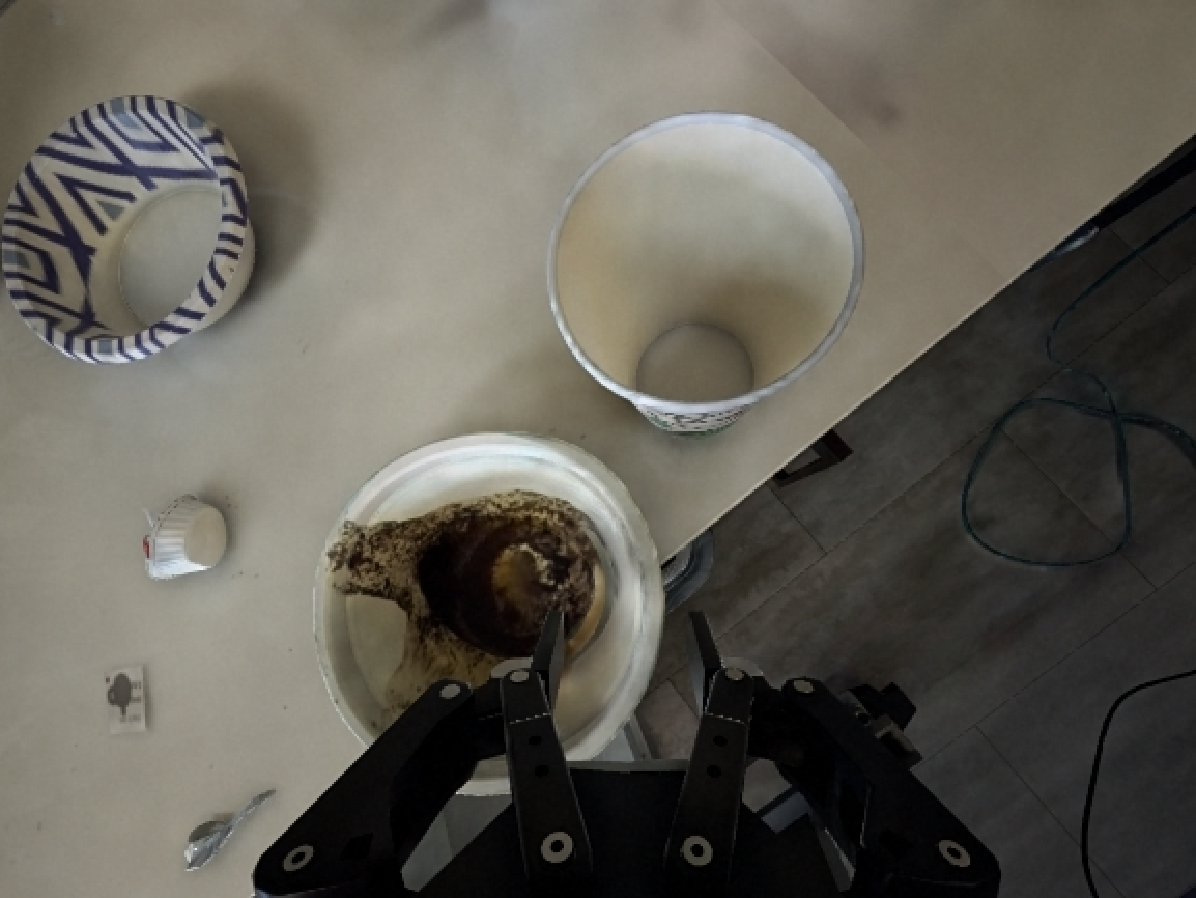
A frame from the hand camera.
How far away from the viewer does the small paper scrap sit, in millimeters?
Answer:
Roughly 272 mm.
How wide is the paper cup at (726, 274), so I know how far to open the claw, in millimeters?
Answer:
Roughly 88 mm.
